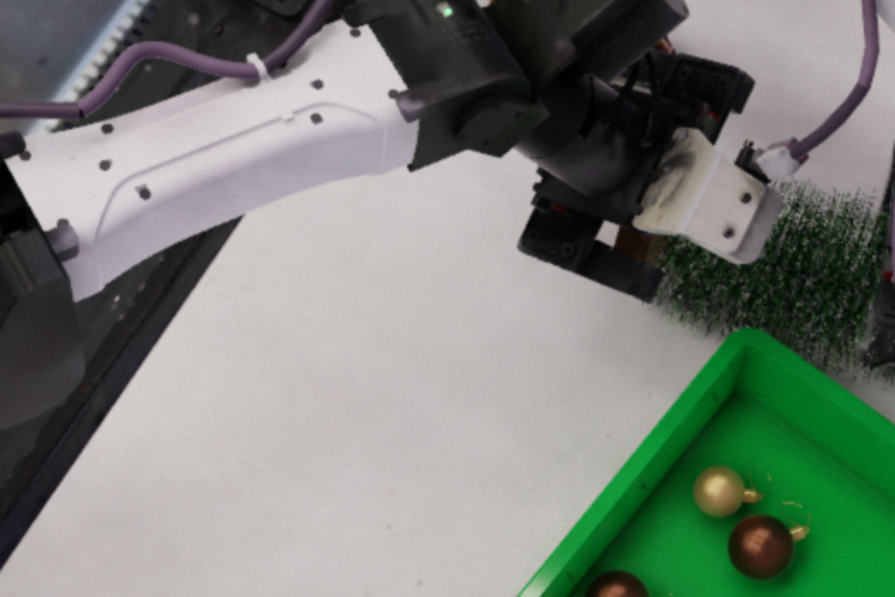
What's the z-distance of the brown ball ornament at (751,547) from the camera? Report lengths in centimeters. Just the number. 98.6
What's the z-distance of the gold ball ornament at (721,492) from the camera? Report lengths in centimeters. Just the number. 100.4
Hey, how wide's the gold ball ornament at (721,492)? Report lengths in centimeters. Just the number. 3.0
Find the true width of the brown ball ornament at (751,547). Report lengths in centimeters. Just the number. 3.9
